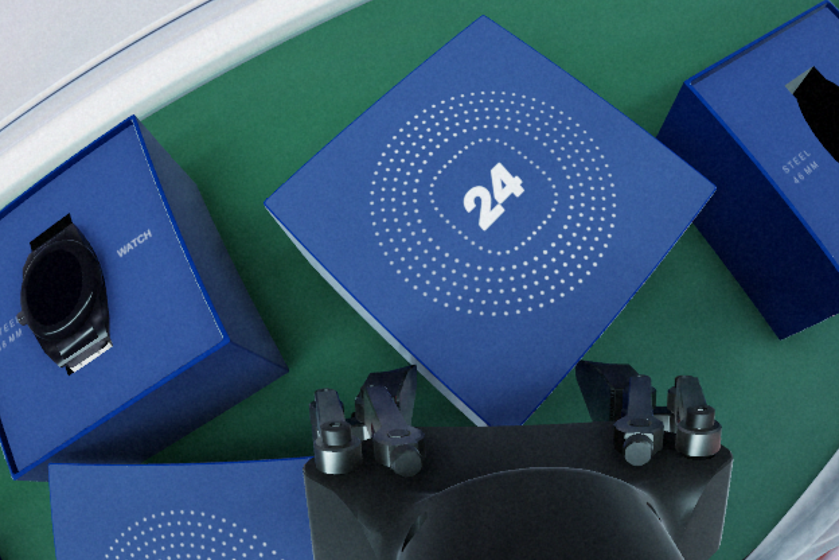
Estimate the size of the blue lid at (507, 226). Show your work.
Physical size ≈ 12.4 cm
Opposite edges: (372, 104), (612, 320)
Size in the image = sqrt((612 - 372)^2 + (320 - 104)^2) = 323 px
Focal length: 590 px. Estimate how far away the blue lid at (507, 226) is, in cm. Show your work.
Depth = focal length * physical size / size in the image = 590 * 12.4 / 323 = 22.7 cm
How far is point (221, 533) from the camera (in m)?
0.165
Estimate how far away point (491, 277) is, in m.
0.202
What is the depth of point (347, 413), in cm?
25.6
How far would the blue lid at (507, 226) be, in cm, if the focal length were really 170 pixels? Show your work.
Depth = focal length * physical size / size in the image = 170 * 12.4 / 323 = 6.5 cm
